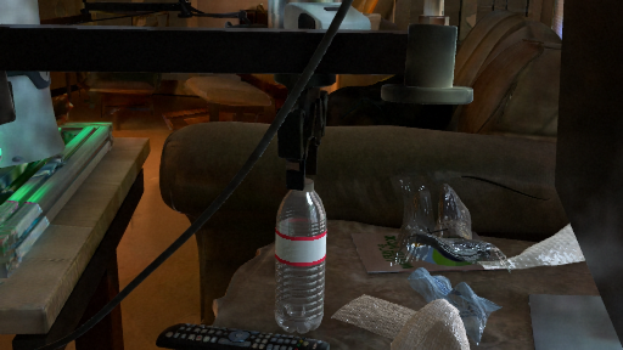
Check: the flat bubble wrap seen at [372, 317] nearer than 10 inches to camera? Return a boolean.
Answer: false
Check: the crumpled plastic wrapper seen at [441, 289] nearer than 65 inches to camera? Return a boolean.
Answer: true
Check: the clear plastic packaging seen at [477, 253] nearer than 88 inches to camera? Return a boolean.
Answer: true
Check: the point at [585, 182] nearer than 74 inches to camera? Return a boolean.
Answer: true
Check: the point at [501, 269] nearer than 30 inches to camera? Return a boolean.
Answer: false
